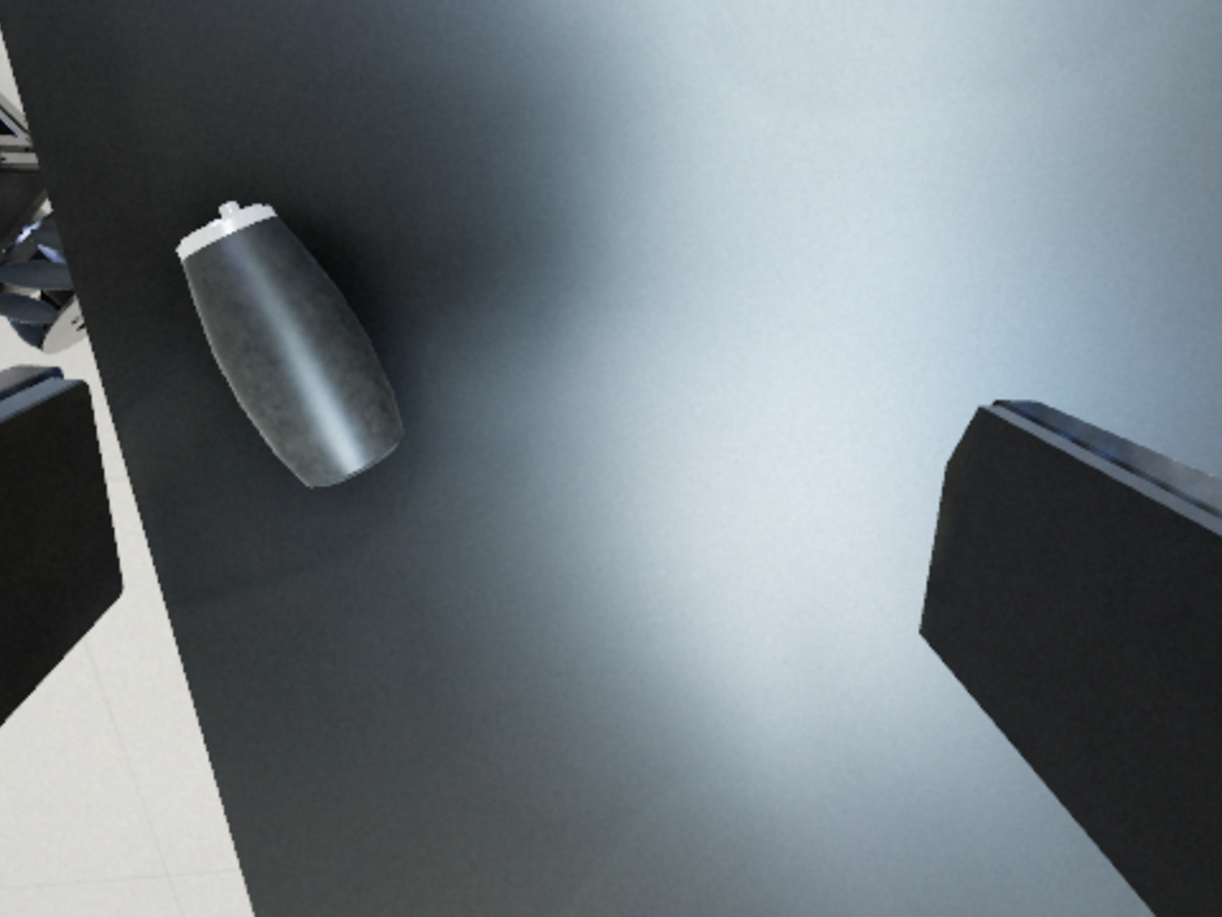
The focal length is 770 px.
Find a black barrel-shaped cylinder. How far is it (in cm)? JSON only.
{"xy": [322, 388], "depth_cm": 13.4}
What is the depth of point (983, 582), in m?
0.07
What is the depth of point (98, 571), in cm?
7.3
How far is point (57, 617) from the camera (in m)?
0.07
